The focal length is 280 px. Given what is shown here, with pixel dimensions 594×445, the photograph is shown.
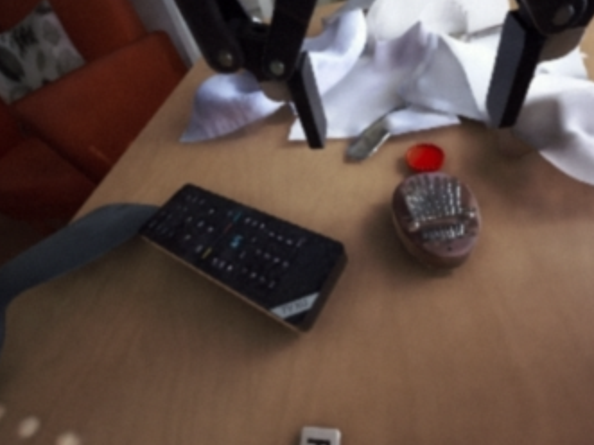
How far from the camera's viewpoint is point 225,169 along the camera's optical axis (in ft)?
0.966

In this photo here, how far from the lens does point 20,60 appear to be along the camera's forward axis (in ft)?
3.959

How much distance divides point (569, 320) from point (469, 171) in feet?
0.375

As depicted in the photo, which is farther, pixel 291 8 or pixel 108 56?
pixel 108 56

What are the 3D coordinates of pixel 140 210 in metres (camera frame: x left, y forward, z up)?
(0.141, 0.287, 0.012)

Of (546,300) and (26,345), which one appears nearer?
(546,300)

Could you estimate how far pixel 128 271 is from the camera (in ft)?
0.826

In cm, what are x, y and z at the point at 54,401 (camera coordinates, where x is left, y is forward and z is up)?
(14.7, 20.4, -11.1)

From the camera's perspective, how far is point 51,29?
3.707 feet

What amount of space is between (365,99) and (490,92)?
0.640 ft

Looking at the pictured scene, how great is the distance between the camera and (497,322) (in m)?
0.139

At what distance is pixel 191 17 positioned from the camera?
0.094m

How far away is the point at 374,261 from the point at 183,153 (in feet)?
0.842

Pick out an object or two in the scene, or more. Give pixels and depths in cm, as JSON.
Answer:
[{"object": "black remote", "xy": [273, 277], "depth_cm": 17.1}, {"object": "round wooden kalimba", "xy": [422, 223], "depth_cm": 16.0}, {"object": "crumpled napkin", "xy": [593, 135], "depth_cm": 15.7}]

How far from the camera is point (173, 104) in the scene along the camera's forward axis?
0.425 m

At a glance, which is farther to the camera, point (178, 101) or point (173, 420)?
point (178, 101)

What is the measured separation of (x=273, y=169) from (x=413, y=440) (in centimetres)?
22.2

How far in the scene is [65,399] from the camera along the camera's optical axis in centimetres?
20.2
